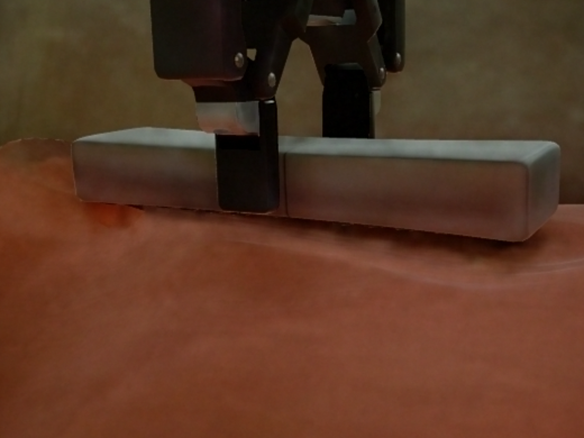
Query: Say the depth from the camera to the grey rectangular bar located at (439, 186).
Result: It's 25.6 centimeters away.
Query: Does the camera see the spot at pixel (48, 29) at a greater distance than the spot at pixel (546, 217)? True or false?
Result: True
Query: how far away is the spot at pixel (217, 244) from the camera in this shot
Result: The camera is 25.9 centimeters from the spot at pixel (217, 244).
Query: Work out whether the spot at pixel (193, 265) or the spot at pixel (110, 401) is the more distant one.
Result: The spot at pixel (193, 265) is further away.
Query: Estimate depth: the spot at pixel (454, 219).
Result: About 25.6 centimeters from the camera.
